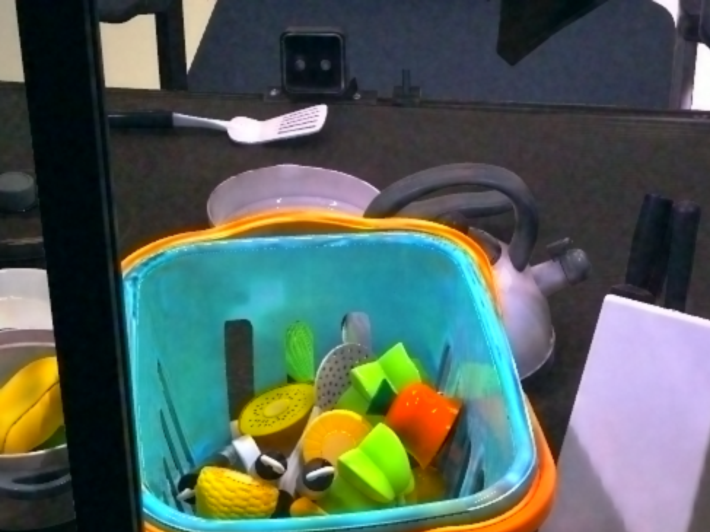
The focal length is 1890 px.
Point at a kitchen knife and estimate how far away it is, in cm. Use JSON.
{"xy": [687, 212], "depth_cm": 91.8}
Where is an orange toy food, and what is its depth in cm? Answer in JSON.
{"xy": [441, 413], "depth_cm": 92.1}
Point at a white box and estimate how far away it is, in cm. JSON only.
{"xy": [640, 484], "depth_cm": 91.5}
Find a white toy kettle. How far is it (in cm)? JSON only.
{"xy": [551, 277], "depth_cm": 109.3}
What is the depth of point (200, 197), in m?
1.262
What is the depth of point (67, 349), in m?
0.616
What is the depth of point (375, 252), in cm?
97.8
